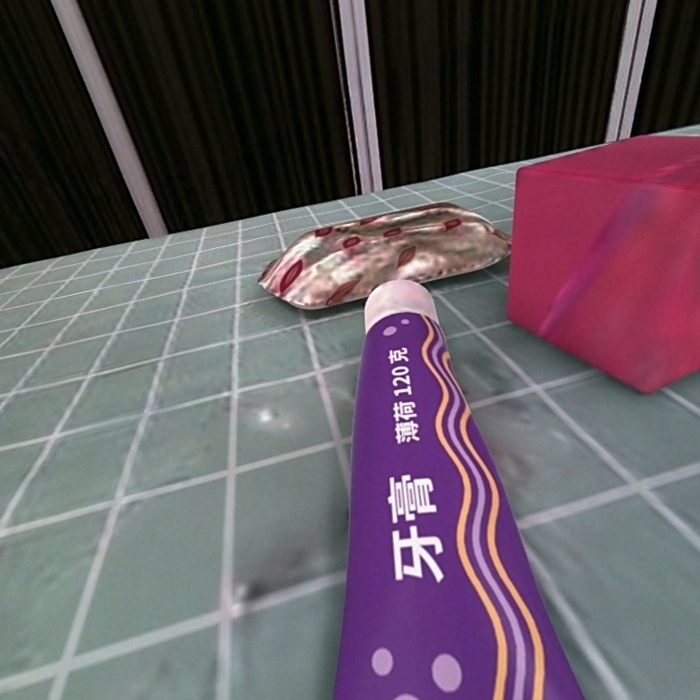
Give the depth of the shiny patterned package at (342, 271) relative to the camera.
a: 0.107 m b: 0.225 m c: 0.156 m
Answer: b
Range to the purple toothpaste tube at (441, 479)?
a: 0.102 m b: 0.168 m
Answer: a
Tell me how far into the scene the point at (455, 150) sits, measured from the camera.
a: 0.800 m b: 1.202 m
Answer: a
